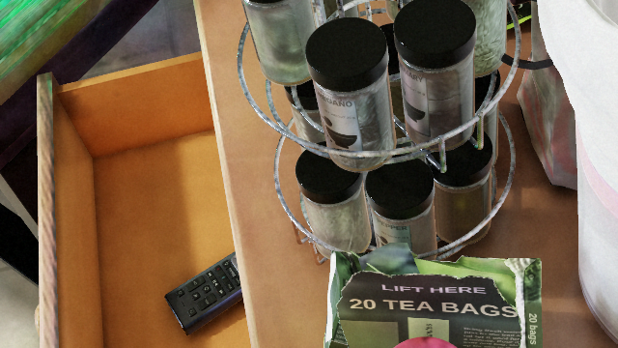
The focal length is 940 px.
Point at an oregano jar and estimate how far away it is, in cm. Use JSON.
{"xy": [356, 90], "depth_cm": 50.8}
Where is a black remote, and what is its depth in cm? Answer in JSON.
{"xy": [201, 297], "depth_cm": 96.1}
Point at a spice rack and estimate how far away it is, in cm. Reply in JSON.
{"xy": [409, 148], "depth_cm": 54.2}
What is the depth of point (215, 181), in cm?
107.8
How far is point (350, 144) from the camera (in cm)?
54.9
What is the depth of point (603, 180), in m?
0.485
